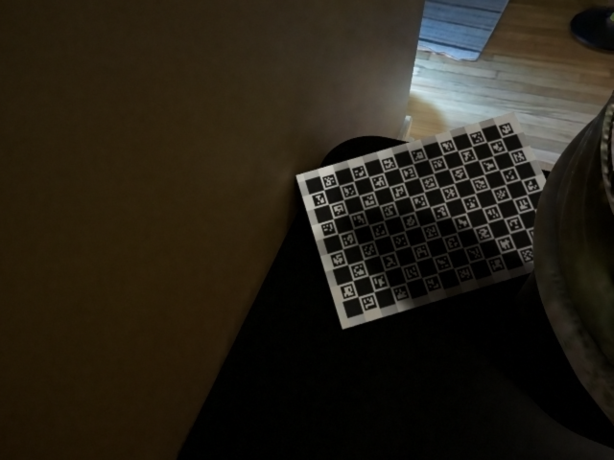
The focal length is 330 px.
**pixel (296, 317) further than 90 cm from cam
Reply YES or NO.**
NO.

**Find the distance between pixel (324, 104) and the camera. Use centimeters. Roughly is fine.**
46 cm.

**Estimate, in the real 3D scene, the distance from pixel (310, 457) to pixel (111, 274). Use centimeters. Roughly is fine.**
27 cm.

**Compute the norm of the vector from pixel (324, 104) to pixel (313, 153). Use centimeters. Roughly is fine.**
7 cm.

**At what distance from the camera does pixel (426, 183) appear (centimeters)? Roughly is fine.**
42 cm.

**At what distance from the camera does pixel (310, 457) appear (centimeters)? Roughly is fine.**
34 cm.

**What's the z-distance of pixel (37, 183) from the camera (centimeters)? Roughly is fine.**
15 cm.

